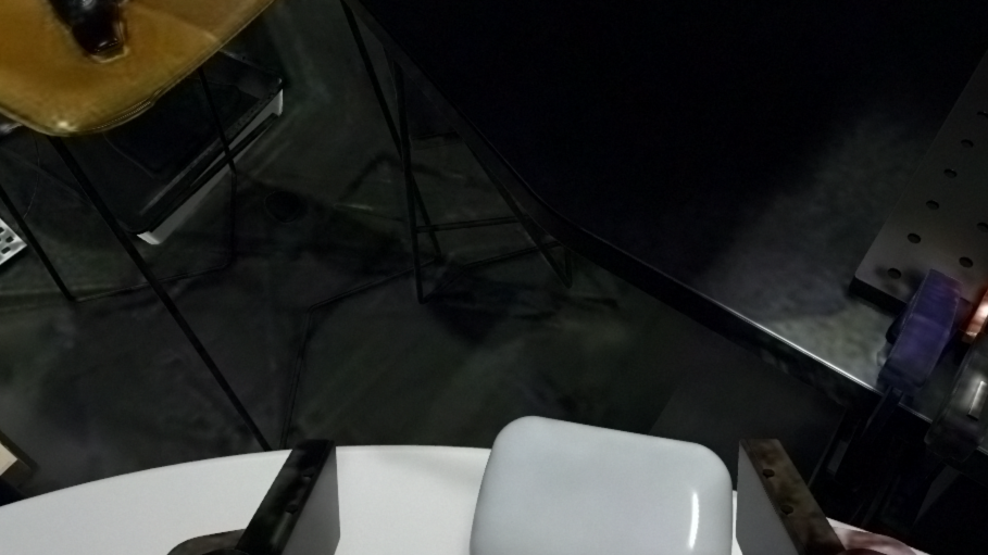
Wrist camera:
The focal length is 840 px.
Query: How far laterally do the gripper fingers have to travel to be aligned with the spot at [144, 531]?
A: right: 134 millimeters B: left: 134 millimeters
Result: B
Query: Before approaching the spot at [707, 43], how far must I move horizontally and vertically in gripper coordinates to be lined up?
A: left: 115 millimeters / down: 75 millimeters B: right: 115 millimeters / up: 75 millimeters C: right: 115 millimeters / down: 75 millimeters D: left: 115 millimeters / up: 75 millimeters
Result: B
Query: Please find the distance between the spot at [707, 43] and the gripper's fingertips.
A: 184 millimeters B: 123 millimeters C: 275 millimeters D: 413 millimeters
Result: D
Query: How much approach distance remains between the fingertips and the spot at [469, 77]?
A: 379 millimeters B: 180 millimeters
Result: A
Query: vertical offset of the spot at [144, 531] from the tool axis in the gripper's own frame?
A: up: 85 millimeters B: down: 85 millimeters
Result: B
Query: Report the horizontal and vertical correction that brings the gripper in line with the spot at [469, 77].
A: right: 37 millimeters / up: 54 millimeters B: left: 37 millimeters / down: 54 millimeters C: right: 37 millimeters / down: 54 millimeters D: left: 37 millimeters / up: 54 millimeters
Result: D
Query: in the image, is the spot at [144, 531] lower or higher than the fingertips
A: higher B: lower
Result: B
